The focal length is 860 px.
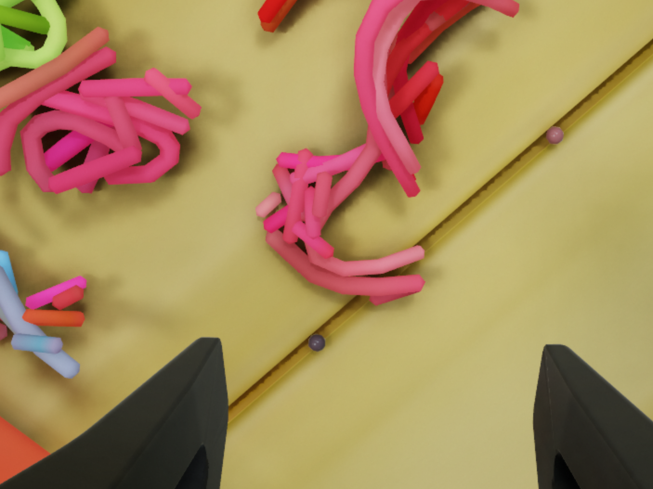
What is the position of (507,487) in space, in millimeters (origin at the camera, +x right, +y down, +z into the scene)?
(68, 91, 318)

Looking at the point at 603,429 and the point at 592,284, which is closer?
the point at 603,429

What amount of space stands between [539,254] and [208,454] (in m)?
0.20

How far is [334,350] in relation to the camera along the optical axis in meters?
0.28

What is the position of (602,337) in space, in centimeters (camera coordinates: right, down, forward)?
(9.9, 3.3, 30.4)

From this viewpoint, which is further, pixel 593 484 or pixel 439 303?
pixel 439 303

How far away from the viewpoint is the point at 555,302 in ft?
0.97

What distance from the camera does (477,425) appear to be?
1.002ft

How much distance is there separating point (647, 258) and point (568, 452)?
21.7 cm

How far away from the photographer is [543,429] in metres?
0.11

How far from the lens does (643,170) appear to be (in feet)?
0.93

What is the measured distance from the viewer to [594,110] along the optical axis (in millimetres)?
273

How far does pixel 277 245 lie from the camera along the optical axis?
0.26m

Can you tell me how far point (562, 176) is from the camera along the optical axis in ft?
0.91

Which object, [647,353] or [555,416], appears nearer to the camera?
[555,416]

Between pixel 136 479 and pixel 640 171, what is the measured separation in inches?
9.51

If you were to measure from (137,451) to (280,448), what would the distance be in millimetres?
215
